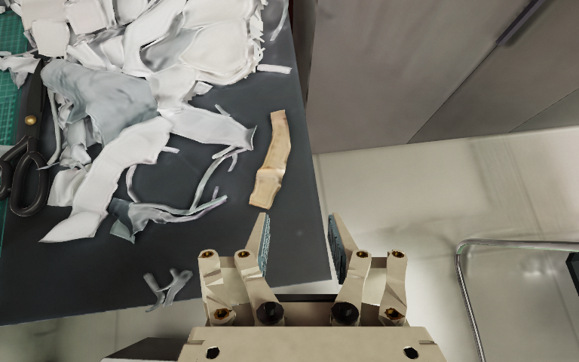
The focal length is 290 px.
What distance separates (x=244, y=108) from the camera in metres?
0.421

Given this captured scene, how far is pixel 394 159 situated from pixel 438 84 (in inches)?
16.96

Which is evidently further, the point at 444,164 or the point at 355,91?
the point at 444,164

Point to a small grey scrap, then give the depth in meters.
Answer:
(148, 277), 0.347 meters

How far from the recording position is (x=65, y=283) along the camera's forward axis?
35.0 centimetres

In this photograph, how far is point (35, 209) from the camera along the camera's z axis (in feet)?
1.202

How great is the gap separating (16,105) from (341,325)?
543 mm

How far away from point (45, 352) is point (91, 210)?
1.030 meters

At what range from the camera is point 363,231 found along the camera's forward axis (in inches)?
44.38

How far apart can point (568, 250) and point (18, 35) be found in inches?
44.03

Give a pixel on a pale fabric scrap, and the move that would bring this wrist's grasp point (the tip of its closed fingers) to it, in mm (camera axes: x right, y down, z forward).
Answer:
(56, 126), offset (-325, -107, 185)

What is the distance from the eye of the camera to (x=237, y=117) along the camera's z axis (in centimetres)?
41.6

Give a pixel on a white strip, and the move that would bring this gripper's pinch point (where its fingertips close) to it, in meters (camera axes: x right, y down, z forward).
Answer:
(105, 178), offset (-0.246, -0.036, 0.164)

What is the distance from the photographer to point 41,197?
370 millimetres

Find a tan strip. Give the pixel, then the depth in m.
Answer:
[277, 168], 0.387 m

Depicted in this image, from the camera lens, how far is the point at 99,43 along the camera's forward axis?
380 millimetres

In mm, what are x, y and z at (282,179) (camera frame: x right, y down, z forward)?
(-10, -3, 389)

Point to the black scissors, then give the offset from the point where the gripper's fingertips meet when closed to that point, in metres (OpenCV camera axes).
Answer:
[38,101], offset (-0.359, -0.144, 0.196)

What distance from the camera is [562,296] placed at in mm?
1059

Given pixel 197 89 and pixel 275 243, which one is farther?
pixel 197 89

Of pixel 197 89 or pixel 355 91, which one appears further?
pixel 355 91

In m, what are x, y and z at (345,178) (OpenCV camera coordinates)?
(0.230, -0.011, 1.192)
